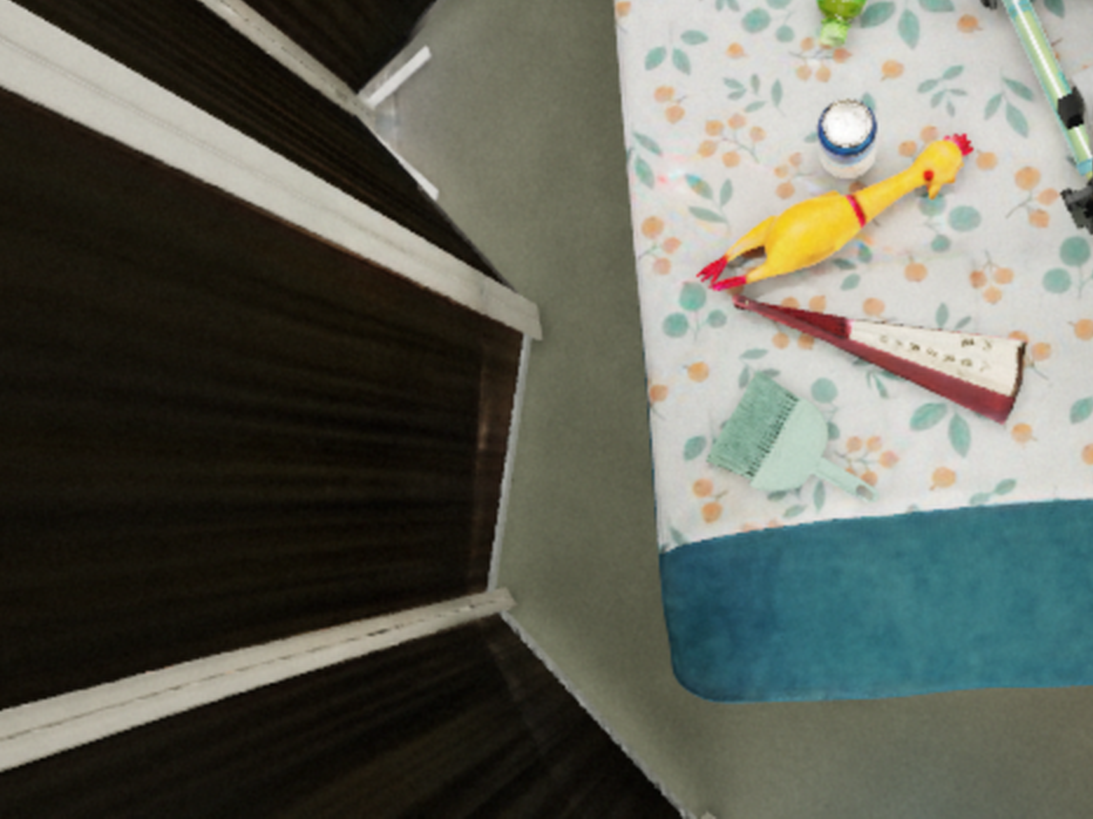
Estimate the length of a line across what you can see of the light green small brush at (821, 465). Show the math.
Physical span ≈ 19.2 cm
Opposite edges: (731, 414), (879, 498)
Apparent span = sqrt((879 - 731)^2 + (498 - 414)^2) = 170 px
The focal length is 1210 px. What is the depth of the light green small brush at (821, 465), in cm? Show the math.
Distance from the camera = focal length * physical span / apparent span = 1210 * 19.2 / 170 = 136.7 cm
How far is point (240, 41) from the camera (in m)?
1.782
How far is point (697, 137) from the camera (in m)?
1.471
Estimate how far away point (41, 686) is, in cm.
96.8
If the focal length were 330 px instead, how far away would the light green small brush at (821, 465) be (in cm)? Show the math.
Distance from the camera = focal length * physical span / apparent span = 330 * 19.2 / 170 = 37.3 cm
